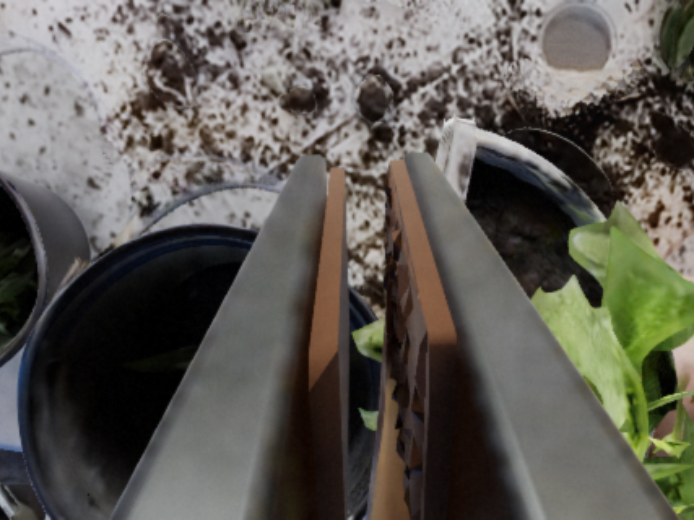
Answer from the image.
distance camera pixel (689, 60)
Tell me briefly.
Looks like 13.0 inches.

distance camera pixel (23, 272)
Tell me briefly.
Looks like 11.9 inches.

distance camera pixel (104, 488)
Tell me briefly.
Looks like 9.6 inches.

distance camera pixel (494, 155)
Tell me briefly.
Looks like 9.2 inches.

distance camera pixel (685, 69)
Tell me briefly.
Looks like 13.0 inches.

